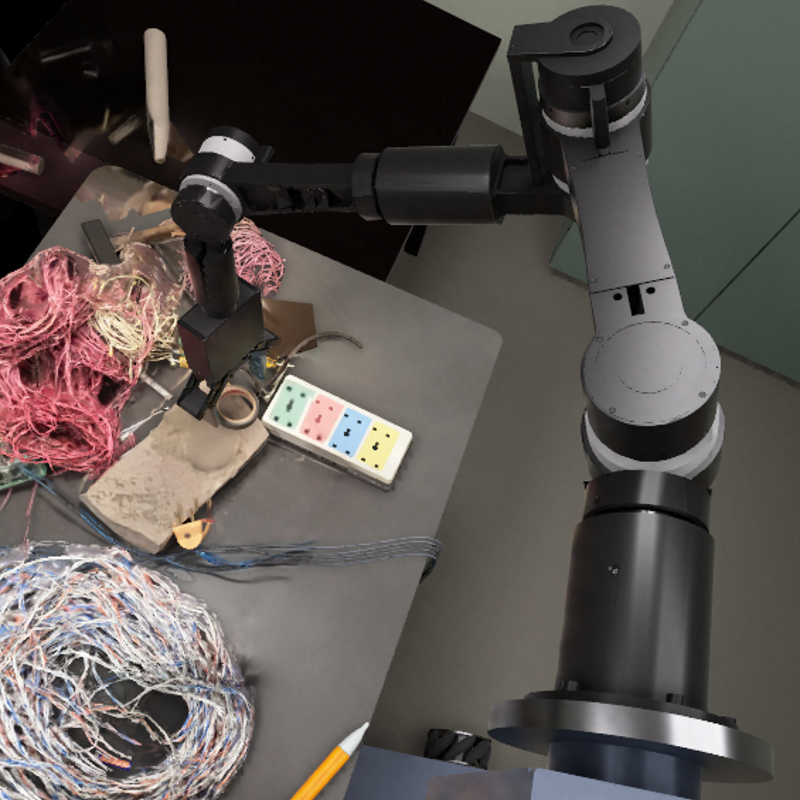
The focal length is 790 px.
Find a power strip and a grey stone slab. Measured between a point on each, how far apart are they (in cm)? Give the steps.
Power strip: pixel (360, 441), depth: about 112.4 cm
Grey stone slab: pixel (146, 513), depth: about 101.7 cm
Difference in the image plane: about 27.7 cm
Depth difference = 112.4 - 101.7 = 10.7 cm
Straight-line distance = sqrt(difference in the image plane^2 + depth difference^2) = sqrt(27.7^2 + 10.7^2) = 29.7 cm
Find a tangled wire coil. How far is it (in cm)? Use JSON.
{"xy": [2, 661], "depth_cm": 90.0}
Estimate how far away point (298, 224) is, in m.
1.33
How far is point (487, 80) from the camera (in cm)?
236.9
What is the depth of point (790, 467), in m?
2.31
